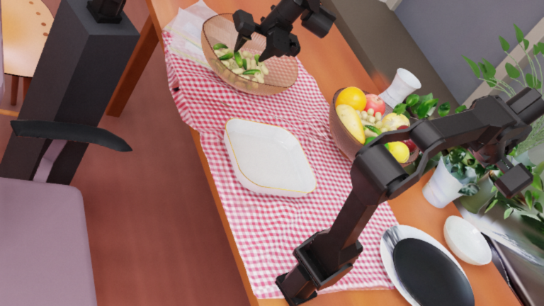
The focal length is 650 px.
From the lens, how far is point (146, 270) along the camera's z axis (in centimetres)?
204.6

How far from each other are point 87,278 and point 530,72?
4.811 feet

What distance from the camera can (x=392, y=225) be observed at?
1550mm

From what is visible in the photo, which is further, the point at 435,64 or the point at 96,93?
the point at 435,64

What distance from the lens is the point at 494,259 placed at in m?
1.69

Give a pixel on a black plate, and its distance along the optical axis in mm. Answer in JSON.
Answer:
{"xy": [426, 278], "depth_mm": 1453}

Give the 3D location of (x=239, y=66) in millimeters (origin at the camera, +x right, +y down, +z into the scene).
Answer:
(-84, -220, 1661)

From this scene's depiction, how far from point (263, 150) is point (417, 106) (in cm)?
48.0

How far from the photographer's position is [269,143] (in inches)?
59.41

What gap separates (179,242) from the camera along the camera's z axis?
2.20 m

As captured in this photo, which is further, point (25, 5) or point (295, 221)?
point (25, 5)

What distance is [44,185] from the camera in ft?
5.05

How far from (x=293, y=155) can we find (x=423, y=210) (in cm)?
40.1

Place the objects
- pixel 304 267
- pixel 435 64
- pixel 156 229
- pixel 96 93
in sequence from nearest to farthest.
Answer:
pixel 304 267 < pixel 96 93 < pixel 156 229 < pixel 435 64

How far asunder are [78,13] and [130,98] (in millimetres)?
1108

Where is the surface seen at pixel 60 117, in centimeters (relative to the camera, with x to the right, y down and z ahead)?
(-52.9, -9.0, 162.5)

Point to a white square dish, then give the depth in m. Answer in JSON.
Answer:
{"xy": [268, 156], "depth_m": 1.470}

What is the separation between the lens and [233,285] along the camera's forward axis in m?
2.19

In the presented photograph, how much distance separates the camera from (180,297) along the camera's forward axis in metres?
2.04

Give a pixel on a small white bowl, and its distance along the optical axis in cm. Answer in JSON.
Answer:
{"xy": [471, 246], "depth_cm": 165.6}
